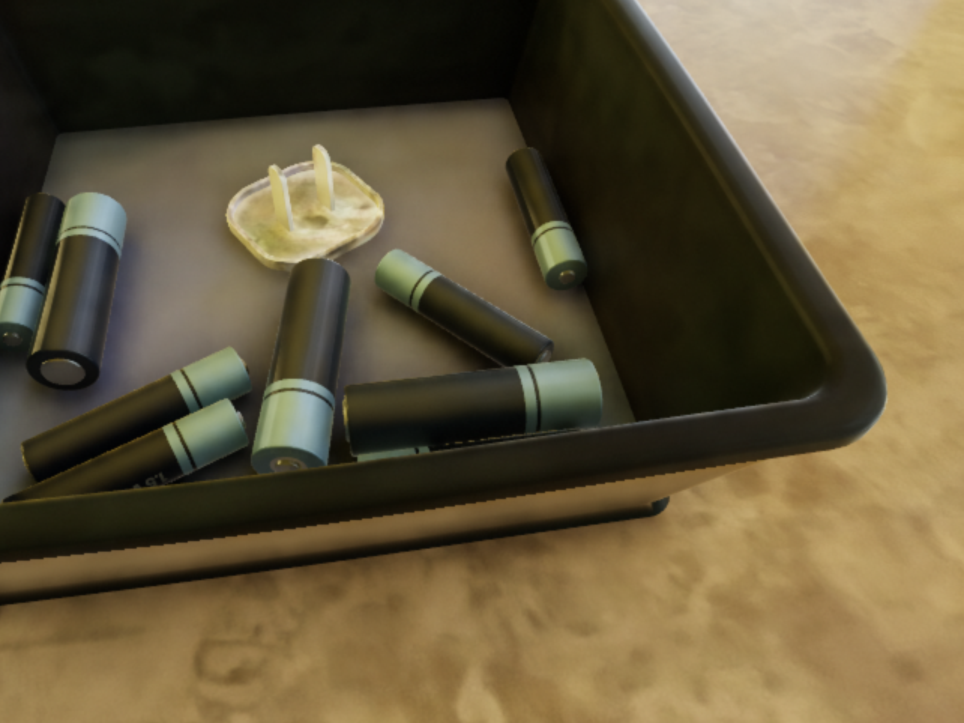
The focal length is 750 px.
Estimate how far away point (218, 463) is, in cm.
14.8
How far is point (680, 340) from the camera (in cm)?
14.2
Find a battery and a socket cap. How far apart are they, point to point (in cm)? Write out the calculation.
Battery: at (89, 260), depth ≈ 16.5 cm
Socket cap: at (290, 233), depth ≈ 18.8 cm
Difference across the image ≈ 4.2 cm
Depth difference = 18.8 - 16.5 = 2.3 cm
Distance = sqrt(difference across the image^2 + depth difference^2) = sqrt(4.2^2 + 2.3^2) = 4.8 cm
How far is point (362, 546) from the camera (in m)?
0.141
